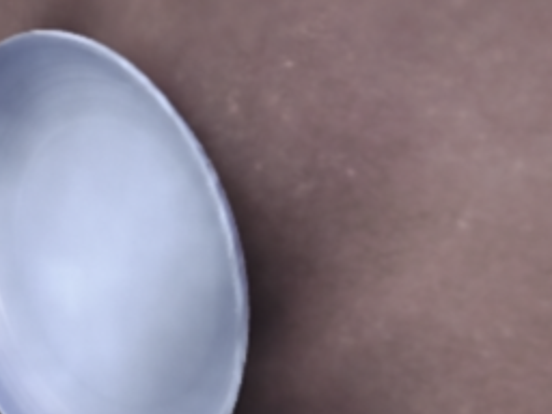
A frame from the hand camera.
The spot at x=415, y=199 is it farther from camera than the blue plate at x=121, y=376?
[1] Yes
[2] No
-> 2
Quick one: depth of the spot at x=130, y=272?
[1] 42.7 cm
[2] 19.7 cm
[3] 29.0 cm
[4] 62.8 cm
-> 2
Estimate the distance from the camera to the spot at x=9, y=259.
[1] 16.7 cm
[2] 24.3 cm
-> 2
